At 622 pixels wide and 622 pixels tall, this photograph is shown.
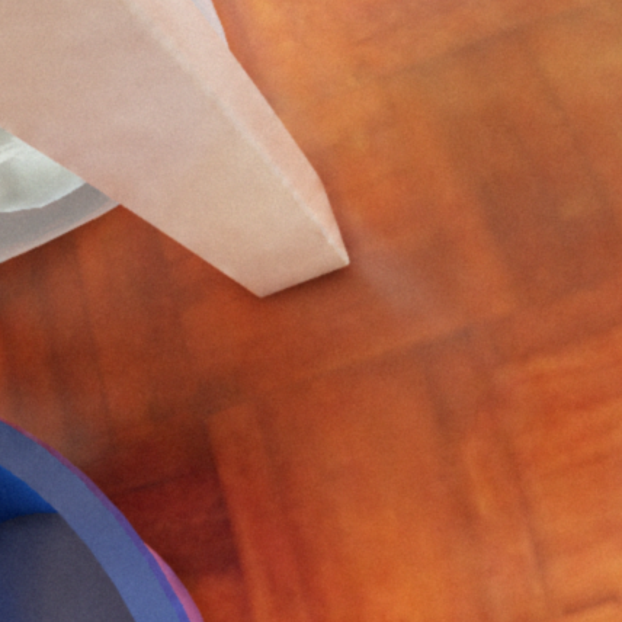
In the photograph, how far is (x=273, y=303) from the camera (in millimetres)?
317

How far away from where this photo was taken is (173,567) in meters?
0.302

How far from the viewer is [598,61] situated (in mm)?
299

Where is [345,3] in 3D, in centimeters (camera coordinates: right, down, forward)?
(2.2, -15.9, 34.0)

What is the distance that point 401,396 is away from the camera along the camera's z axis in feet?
0.961

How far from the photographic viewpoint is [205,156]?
18.9cm

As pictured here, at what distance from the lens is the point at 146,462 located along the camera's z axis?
1.039 feet

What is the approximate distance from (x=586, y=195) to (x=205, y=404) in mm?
196

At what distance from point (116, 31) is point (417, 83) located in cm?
21.6

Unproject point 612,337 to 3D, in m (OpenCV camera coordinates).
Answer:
(0.127, 0.009, 0.275)

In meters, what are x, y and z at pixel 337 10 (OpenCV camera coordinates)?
(0.018, -0.155, 0.341)

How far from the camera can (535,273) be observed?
0.289 m

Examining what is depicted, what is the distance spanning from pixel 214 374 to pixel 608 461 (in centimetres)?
17.8

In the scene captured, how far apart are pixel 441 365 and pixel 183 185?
0.142 metres

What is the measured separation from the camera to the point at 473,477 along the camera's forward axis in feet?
0.912

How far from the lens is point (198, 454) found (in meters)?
0.311
